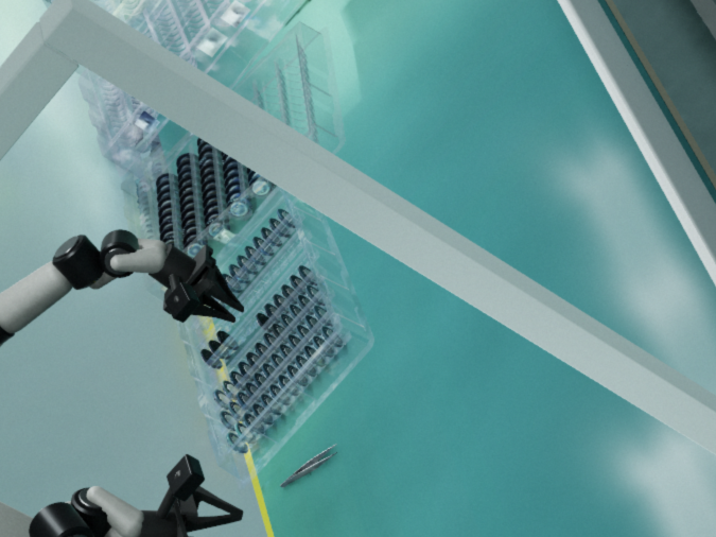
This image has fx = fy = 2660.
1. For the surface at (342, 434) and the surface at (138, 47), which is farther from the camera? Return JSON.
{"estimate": "surface at (342, 434)"}
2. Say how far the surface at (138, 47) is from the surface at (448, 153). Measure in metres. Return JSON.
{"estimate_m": 1.61}
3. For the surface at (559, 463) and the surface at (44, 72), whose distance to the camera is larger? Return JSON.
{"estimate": "surface at (559, 463)"}
